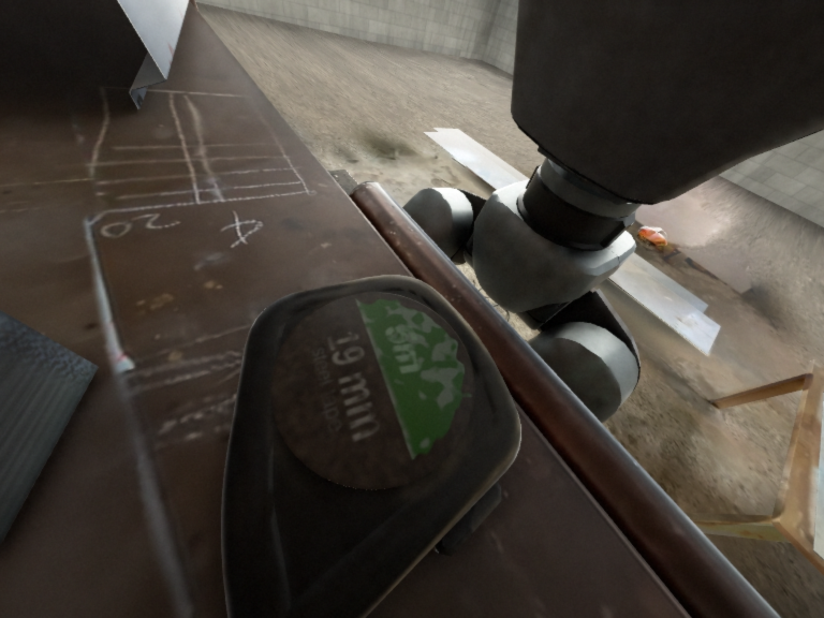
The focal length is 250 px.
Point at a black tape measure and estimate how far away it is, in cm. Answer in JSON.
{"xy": [355, 501], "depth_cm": 4.9}
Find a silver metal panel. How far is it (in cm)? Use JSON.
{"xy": [155, 26], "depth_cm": 19.3}
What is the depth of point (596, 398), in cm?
21.4
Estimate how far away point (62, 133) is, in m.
0.156
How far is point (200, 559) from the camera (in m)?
0.065
